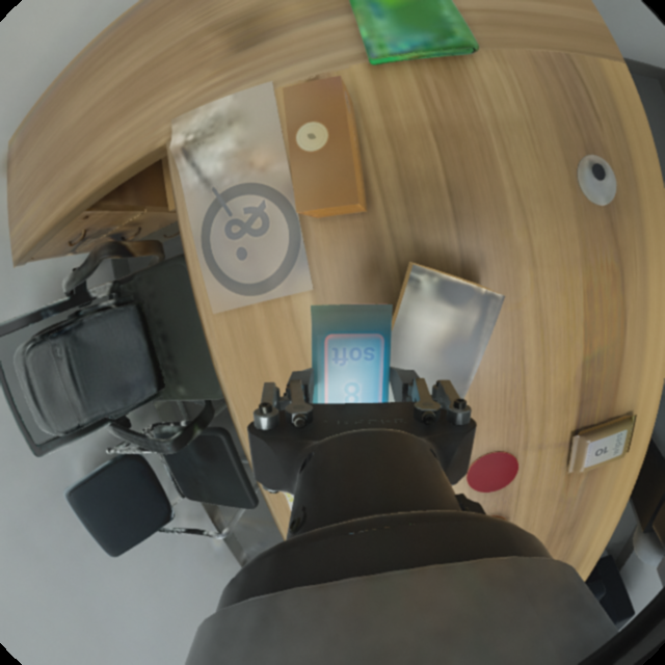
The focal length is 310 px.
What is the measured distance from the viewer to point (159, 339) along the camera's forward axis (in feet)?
2.94

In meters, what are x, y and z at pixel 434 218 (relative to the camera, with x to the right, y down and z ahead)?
(0.122, -0.136, 0.344)

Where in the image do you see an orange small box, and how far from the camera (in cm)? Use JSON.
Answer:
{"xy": [328, 163], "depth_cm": 28.4}

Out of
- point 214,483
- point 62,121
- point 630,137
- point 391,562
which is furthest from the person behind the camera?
point 214,483

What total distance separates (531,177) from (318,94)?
0.881 ft

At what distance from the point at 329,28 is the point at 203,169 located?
0.915ft

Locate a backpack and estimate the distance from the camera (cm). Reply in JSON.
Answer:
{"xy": [115, 382], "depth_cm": 76.7}

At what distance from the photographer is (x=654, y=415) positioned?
0.32 m

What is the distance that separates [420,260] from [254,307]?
0.23 meters

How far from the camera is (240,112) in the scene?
35.2cm

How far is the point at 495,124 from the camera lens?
290 mm

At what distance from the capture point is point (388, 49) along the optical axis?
0.876ft

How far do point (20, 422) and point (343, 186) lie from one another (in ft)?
3.55

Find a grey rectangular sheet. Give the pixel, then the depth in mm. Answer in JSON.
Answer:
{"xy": [241, 138], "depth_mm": 362}

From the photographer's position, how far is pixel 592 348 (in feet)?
1.09

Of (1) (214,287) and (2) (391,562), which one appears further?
(1) (214,287)

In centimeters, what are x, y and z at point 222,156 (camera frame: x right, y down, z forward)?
(-15.4, -24.7, 37.4)

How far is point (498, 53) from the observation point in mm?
254

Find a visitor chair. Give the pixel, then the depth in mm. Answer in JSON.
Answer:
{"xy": [209, 469], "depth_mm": 1100}

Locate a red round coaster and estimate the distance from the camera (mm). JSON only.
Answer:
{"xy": [486, 471], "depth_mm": 416}

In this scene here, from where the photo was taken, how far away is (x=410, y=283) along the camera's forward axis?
0.28 m
